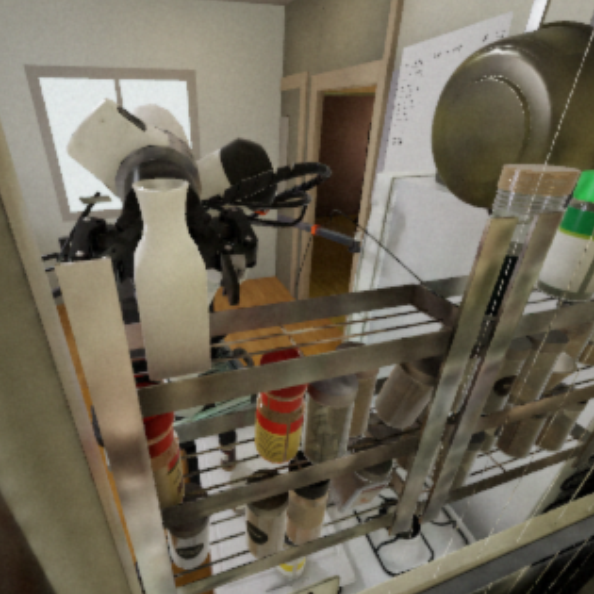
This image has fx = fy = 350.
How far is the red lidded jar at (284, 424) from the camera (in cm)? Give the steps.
True size ≈ 4.0 cm
Edges: (256, 423), (301, 426)
Size in the image = √((301 - 256)² + (426 - 423)²) = 45 px
Distance from the camera = focal length · true size / size in the image = 350 · 4.0 / 45 = 31.1 cm
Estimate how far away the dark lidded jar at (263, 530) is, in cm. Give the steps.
True size ≈ 4.1 cm
Edges: (245, 530), (284, 530)
Size in the image = 284 - 245 = 39 px
Distance from the camera = focal length · true size / size in the image = 350 · 4.1 / 39 = 36.8 cm
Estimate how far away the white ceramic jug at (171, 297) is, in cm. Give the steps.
True size ≈ 13.8 cm
Edges: (166, 179), (175, 376)
Size in the image = √((175 - 166)² + (376 - 179)²) = 197 px
Distance from the camera = focal length · true size / size in the image = 350 · 13.8 / 197 = 24.5 cm
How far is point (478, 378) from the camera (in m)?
0.32
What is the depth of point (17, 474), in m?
0.20
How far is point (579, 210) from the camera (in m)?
0.34
